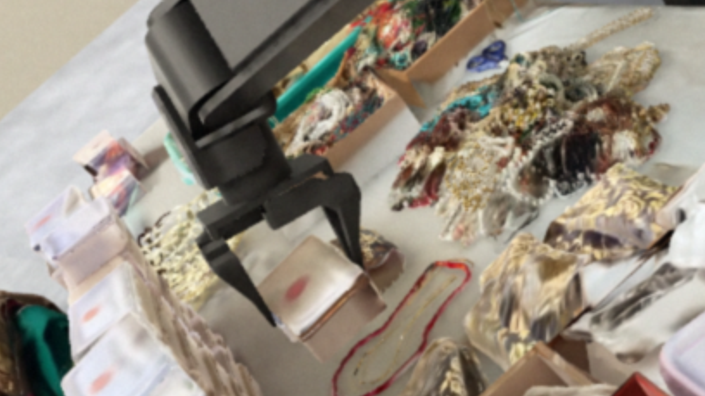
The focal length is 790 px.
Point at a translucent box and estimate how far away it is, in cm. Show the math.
Position in the image: (323, 305)
Edge pixels: (287, 328), (354, 264)
Size in pixels = √((354 − 287)² + (328 − 264)²) = 93 px
Actual size ≈ 6.8 cm
Distance from the camera = focal length × actual size / size in pixels = 790 × 6.8 / 93 = 57.8 cm
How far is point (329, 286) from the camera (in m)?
0.586
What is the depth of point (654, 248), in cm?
55.4
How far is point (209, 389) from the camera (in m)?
0.613
